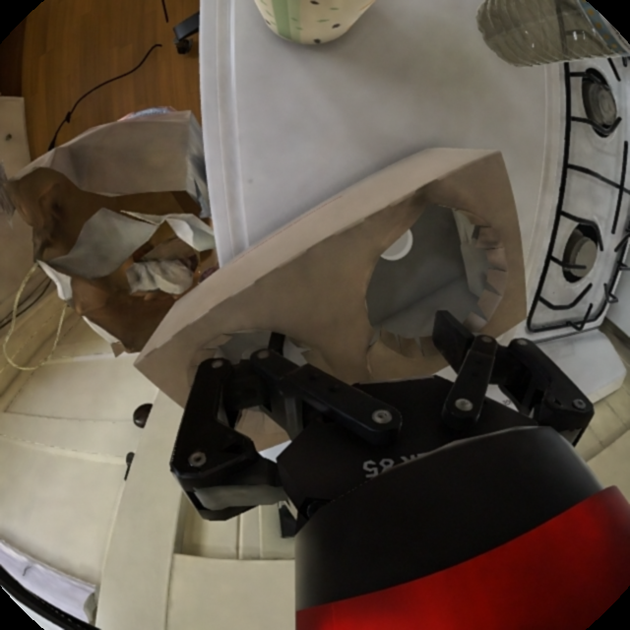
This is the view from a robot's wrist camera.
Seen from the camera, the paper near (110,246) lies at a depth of 13.0 inches.
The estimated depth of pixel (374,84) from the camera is 5.4 inches.
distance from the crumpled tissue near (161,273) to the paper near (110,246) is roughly 3.6 inches
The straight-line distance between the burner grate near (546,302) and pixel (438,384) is 12.2 inches.
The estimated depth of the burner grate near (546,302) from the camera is 11.0 inches.
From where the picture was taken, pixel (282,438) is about 7.1 inches away.
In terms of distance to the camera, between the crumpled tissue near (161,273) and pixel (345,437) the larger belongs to the crumpled tissue near (161,273).
